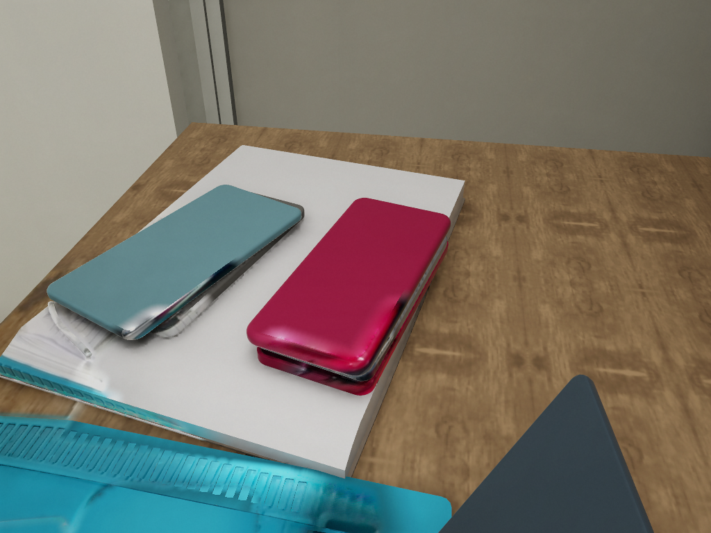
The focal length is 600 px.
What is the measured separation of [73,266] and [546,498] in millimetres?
375

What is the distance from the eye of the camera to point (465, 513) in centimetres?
18.5

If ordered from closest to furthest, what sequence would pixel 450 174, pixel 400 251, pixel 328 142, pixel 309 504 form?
1. pixel 309 504
2. pixel 400 251
3. pixel 450 174
4. pixel 328 142

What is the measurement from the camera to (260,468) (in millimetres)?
291

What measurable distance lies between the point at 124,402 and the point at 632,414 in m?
0.27

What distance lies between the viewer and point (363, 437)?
12.17 inches

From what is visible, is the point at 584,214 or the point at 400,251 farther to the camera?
the point at 584,214

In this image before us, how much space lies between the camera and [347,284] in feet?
1.12

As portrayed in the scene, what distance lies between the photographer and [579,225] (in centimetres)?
48.0

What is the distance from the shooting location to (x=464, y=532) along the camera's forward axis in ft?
0.59

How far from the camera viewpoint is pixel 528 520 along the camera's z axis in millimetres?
163

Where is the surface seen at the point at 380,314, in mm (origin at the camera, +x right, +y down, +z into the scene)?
(13, 25, 319)

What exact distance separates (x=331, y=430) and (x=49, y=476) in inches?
5.35

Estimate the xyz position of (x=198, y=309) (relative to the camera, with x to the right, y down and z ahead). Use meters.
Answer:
(-0.092, 0.025, 0.355)

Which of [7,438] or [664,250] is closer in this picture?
[7,438]

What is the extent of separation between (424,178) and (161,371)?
27.4cm

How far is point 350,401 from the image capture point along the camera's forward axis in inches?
12.02
